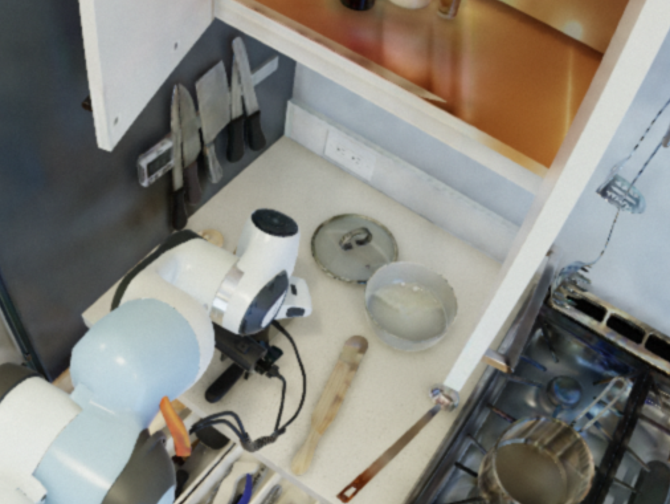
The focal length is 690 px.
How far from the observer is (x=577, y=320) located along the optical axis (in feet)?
4.28

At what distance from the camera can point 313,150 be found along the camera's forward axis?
1.55m

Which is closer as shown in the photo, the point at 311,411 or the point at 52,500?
the point at 52,500

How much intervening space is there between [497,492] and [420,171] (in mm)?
678

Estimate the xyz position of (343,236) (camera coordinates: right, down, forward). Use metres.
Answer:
(0.017, -0.030, 1.353)

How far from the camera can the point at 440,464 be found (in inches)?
44.27

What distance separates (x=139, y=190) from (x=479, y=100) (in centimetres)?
61.7

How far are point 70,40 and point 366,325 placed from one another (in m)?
0.75

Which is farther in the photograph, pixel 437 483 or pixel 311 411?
pixel 311 411

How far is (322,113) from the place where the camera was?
149.1cm

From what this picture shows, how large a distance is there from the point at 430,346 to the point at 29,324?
2.376ft

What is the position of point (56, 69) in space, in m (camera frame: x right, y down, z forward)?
(-0.365, -0.230, 0.830)

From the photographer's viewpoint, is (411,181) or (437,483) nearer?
(437,483)

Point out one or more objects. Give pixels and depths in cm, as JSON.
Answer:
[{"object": "stovetop grates", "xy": [442, 474], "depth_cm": 109.9}]

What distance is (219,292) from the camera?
902mm

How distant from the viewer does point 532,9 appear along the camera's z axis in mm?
1027

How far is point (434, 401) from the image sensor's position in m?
1.23

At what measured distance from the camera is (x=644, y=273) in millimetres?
1254
